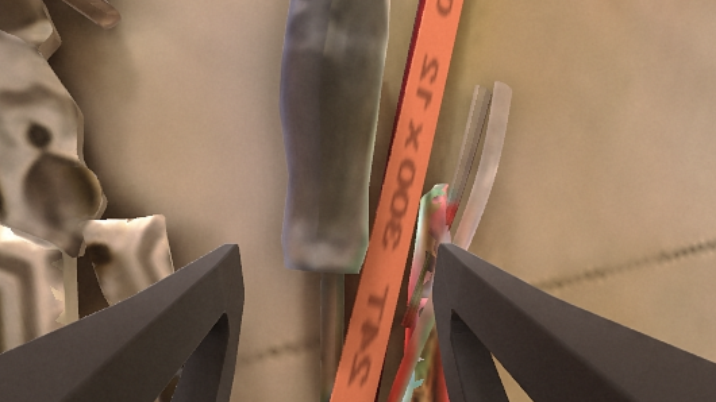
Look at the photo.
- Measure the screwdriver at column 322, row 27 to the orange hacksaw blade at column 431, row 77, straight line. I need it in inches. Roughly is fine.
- 2 inches
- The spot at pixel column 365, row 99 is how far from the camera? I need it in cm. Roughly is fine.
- 14 centimeters
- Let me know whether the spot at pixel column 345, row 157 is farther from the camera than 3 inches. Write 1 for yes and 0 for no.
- 1
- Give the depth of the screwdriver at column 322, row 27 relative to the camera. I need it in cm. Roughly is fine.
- 13 centimeters
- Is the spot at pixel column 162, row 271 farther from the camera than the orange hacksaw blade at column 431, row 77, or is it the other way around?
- the orange hacksaw blade at column 431, row 77
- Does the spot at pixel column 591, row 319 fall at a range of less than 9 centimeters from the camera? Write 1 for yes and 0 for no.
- 1
